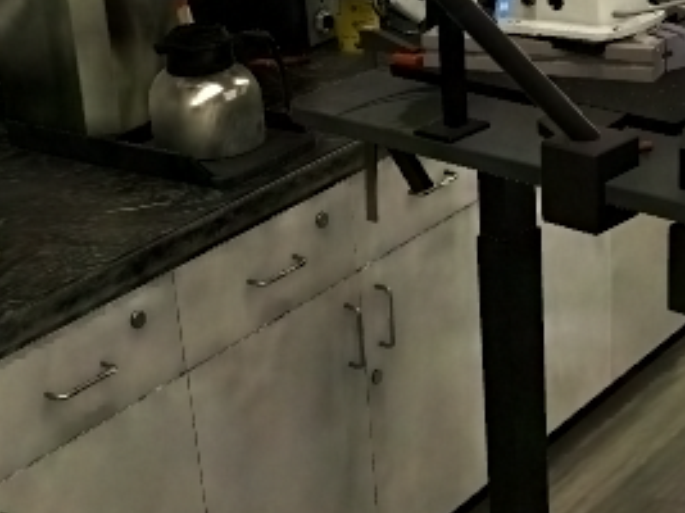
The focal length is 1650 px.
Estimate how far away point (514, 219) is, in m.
2.30
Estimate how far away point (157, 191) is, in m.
2.35
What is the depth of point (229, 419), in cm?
241.5
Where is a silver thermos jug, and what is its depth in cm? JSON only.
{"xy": [206, 124], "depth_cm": 236.7}
